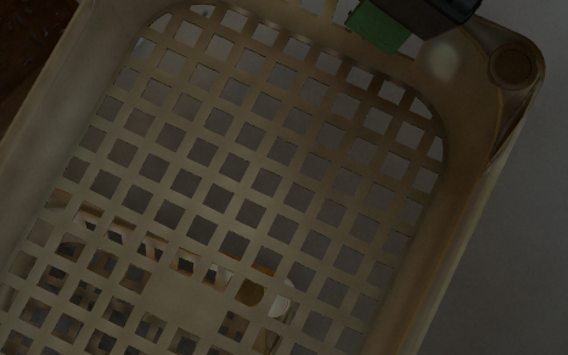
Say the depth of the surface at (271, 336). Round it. About 69 cm.
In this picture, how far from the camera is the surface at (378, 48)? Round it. Its depth is about 50 cm.
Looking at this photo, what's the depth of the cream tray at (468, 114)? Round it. I'd say 50 cm.
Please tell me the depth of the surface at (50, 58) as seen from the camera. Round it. I'd estimate 50 cm.
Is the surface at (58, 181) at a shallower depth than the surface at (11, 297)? Yes
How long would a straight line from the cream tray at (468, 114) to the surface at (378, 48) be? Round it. My estimate is 4 cm.
